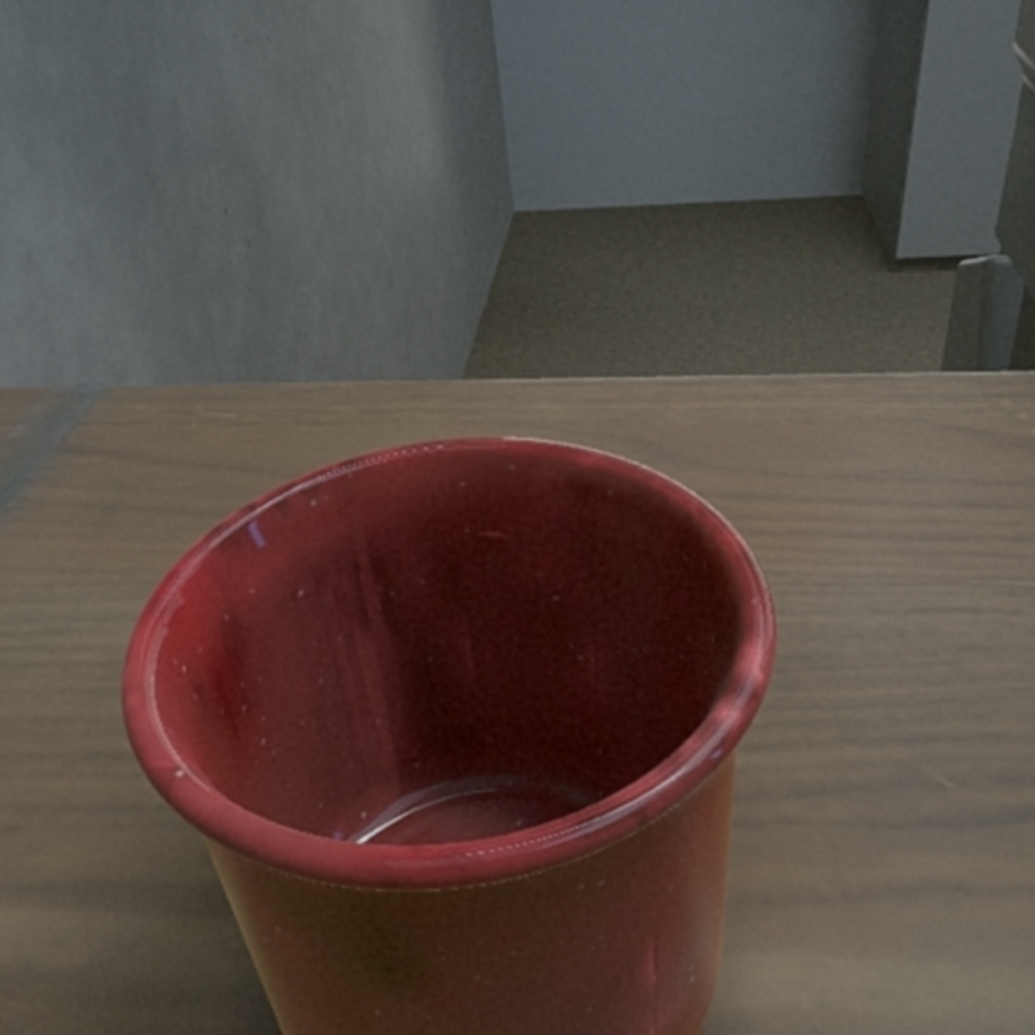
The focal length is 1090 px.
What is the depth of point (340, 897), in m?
0.129
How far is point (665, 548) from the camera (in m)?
0.173
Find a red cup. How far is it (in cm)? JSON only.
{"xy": [333, 696], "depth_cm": 20.1}
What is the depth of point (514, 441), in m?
0.187
